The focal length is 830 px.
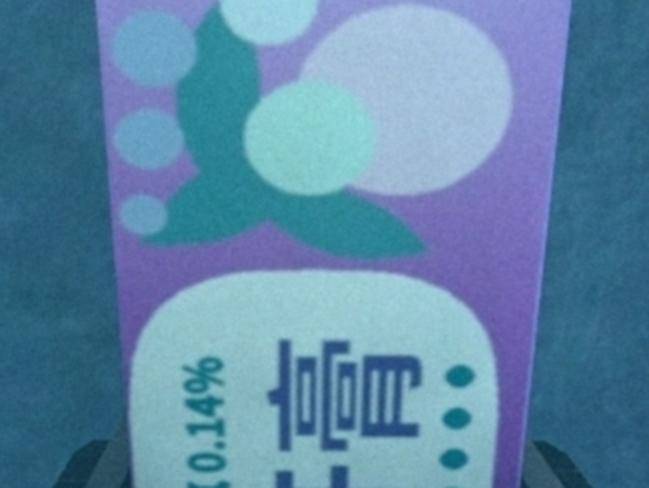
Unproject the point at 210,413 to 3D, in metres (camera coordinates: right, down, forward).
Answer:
(-0.015, 0.022, 0.110)

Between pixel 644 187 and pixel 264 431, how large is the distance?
1.123ft

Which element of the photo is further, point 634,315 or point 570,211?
point 634,315

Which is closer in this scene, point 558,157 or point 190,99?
point 190,99

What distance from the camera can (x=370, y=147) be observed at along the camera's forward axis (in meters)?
0.097

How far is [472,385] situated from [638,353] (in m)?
0.347

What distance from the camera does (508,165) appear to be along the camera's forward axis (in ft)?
0.321

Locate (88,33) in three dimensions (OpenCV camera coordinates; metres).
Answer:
(-0.083, -0.074, 0.282)

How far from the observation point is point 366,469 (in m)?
0.114

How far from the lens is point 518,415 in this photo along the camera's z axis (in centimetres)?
11.1

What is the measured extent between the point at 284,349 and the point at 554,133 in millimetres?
42

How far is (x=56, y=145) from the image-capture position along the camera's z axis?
11.22 inches

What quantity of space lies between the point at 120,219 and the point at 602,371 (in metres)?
0.363

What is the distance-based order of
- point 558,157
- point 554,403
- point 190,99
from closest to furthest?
point 190,99 → point 558,157 → point 554,403

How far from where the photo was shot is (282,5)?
0.090 metres

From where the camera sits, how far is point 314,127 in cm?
9.5

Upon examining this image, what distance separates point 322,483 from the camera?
0.375ft

